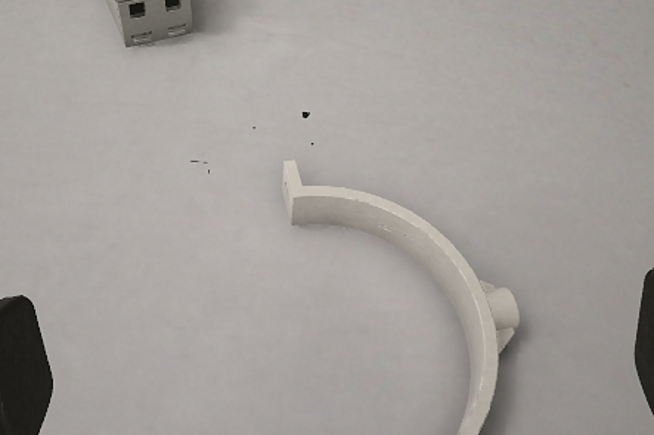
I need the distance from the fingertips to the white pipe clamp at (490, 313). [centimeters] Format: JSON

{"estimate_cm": 13.4}

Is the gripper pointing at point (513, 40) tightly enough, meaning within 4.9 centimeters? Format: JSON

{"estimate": false}

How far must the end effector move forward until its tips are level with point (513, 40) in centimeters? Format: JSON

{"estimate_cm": 26.8}

